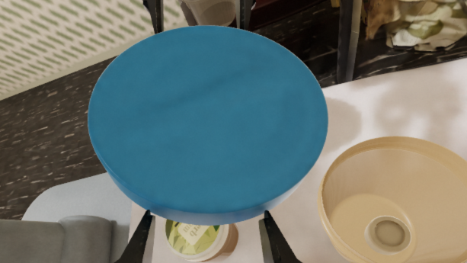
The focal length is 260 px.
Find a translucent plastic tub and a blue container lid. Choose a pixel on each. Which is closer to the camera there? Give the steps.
Translucent plastic tub: at (212, 0), depth ~ 64.3 cm
Blue container lid: at (182, 131), depth ~ 13.4 cm
Compare the depths: 13.4 < 64.3
Answer: blue container lid
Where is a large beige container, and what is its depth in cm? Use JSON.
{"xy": [407, 174], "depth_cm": 29.9}
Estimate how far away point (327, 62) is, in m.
1.026
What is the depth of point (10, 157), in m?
1.587
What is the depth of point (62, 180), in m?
1.329
